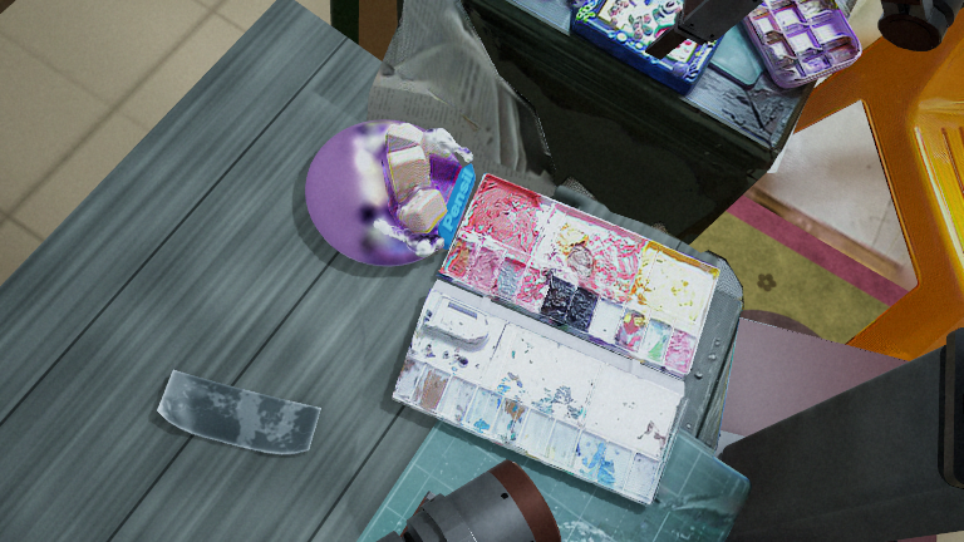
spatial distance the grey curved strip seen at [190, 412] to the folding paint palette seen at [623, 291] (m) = 0.47
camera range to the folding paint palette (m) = 0.99
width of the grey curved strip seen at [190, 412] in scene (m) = 0.06
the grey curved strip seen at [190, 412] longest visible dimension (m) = 0.15
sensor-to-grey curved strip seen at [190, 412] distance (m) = 0.88
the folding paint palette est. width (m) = 0.29
